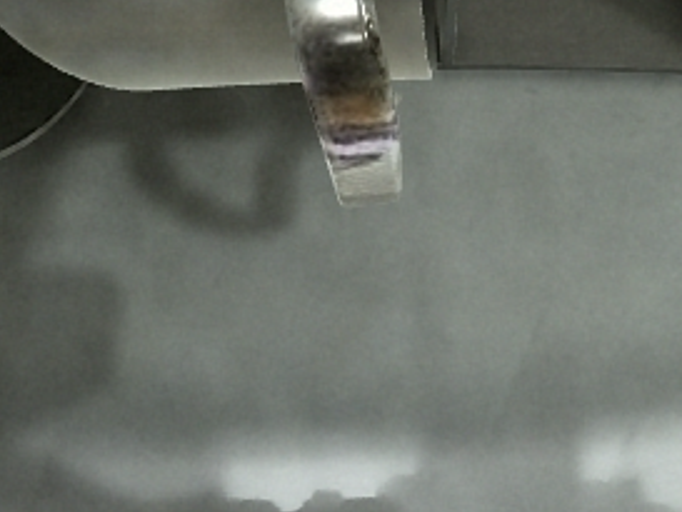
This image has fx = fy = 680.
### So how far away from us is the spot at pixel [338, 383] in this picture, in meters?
~0.209 m

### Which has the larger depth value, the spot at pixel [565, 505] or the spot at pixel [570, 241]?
the spot at pixel [570, 241]

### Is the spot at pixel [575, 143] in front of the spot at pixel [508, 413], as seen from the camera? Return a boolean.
false

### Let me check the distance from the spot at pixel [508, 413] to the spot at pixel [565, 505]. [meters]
~0.034 m

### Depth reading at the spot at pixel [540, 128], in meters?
~0.250 m

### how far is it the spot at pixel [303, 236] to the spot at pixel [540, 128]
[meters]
~0.100 m

